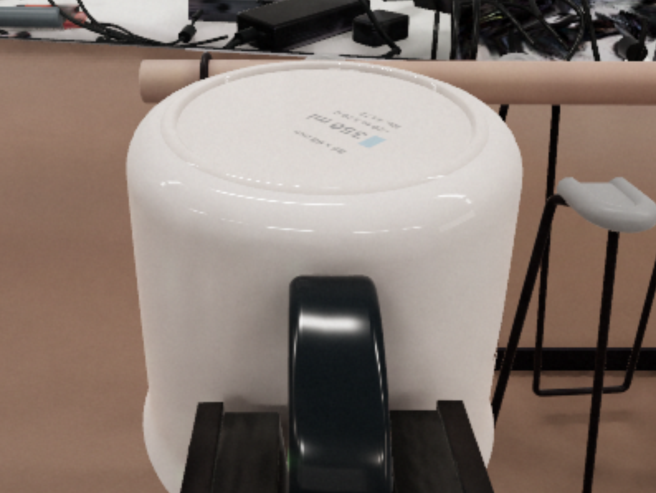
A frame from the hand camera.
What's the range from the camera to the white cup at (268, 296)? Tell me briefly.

The z-distance from the camera to the white cup at (268, 296) is 5.2 inches.

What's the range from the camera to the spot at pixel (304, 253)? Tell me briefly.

The z-distance from the camera to the spot at pixel (304, 253) is 5.0 inches.

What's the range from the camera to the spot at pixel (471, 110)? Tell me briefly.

The z-distance from the camera to the spot at pixel (471, 110) is 6.3 inches.

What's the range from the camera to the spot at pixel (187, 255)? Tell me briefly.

The z-distance from the camera to the spot at pixel (187, 255) is 5.3 inches.

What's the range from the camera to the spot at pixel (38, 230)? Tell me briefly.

The z-distance from the camera to the spot at pixel (38, 230) is 18.4 inches.

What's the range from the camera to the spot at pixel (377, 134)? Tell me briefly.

The z-distance from the camera to the spot at pixel (377, 134) is 6.0 inches.

